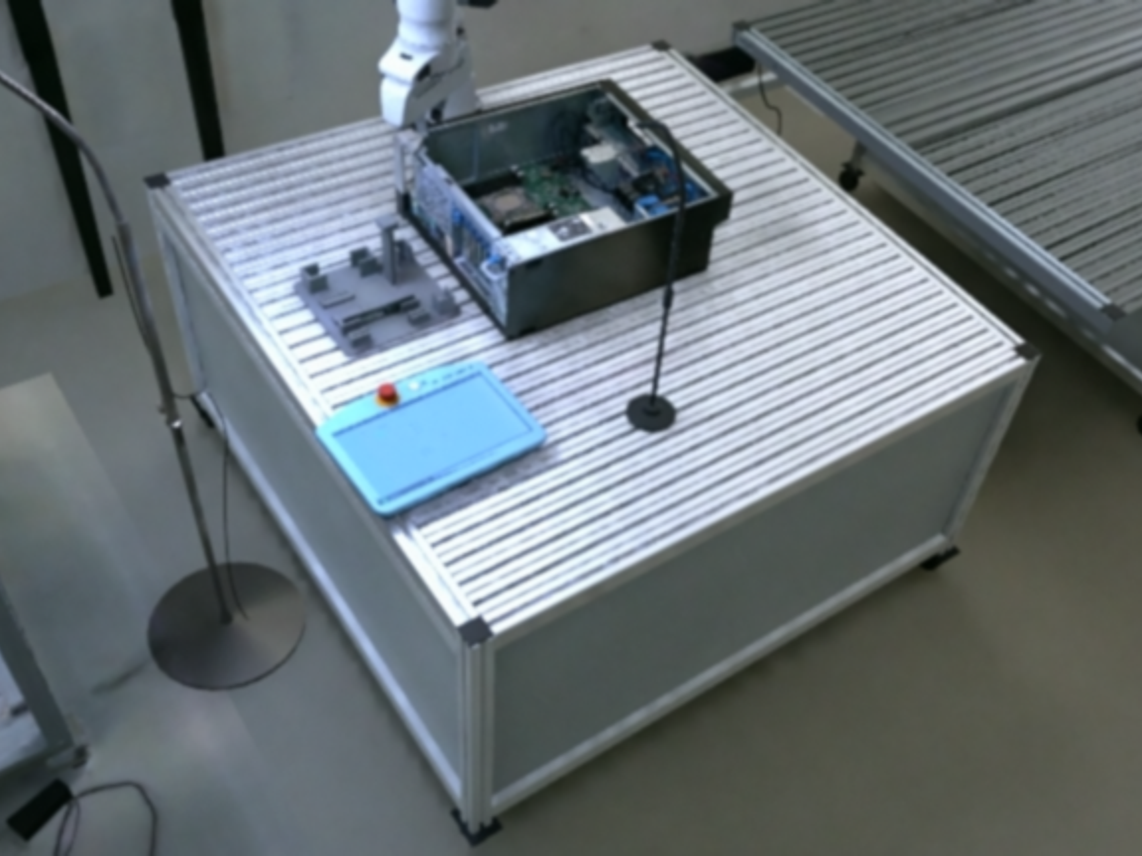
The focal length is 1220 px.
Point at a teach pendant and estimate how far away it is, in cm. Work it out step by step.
Pixel: (425, 428)
Edges: (343, 472), (511, 393)
Apparent size = √((511 − 343)² + (472 − 393)²) = 186 px
Actual size ≈ 29.8 cm
Distance = focal length × actual size / apparent size = 1220 × 29.8 / 186 = 195.5 cm
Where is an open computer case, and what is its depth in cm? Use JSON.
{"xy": [453, 193], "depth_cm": 209.3}
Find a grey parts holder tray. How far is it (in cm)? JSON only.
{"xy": [363, 290], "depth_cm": 214.1}
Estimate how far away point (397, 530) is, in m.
1.806
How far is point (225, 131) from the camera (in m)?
3.037
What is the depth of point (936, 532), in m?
2.611
